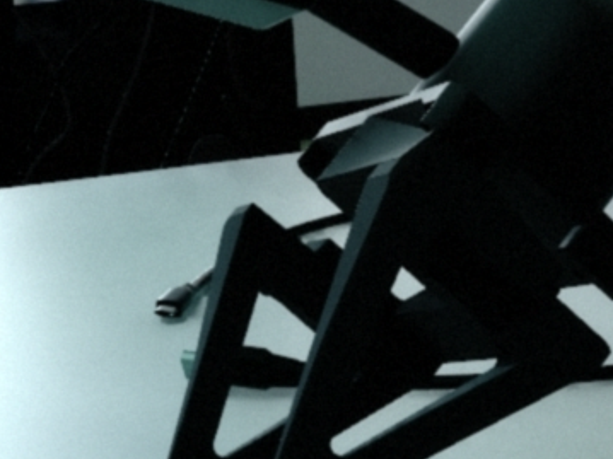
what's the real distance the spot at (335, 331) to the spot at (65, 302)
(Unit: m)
The segment joining the spot at (335, 331) and the spot at (65, 302) has a length of 0.580 meters.
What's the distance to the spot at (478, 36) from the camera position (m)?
The camera is separated from the spot at (478, 36) by 0.746 meters.
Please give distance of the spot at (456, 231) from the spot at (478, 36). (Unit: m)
The Euclidean distance from the spot at (456, 231) to the spot at (478, 36) measures 0.081 meters.
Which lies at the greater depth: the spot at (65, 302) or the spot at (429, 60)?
Of the pair the spot at (65, 302) and the spot at (429, 60), the one farther out is the spot at (65, 302).
